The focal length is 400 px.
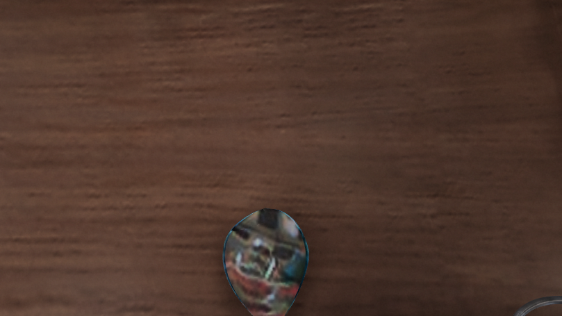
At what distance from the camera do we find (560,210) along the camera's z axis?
17.5cm

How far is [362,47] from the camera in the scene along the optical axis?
0.194 m

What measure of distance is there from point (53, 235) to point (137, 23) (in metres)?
0.104

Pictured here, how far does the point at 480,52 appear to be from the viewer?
0.643ft

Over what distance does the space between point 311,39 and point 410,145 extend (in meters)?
0.069

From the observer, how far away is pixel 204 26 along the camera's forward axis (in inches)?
7.63

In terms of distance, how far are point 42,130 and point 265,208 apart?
111 mm

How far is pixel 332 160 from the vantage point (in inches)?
6.97

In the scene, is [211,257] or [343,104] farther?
[343,104]

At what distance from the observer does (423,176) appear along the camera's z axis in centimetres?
17.7

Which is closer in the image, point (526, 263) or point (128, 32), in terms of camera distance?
point (526, 263)

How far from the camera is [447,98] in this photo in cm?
18.8

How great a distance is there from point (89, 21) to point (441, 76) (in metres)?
0.170

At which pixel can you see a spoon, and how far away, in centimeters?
(277, 272), 14.3 centimeters

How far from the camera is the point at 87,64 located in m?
0.185

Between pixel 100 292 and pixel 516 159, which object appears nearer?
pixel 100 292

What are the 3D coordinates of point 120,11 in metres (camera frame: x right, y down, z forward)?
(-0.078, -0.071, 0.194)

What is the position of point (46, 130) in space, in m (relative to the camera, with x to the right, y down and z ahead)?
(-0.103, -0.012, 0.175)
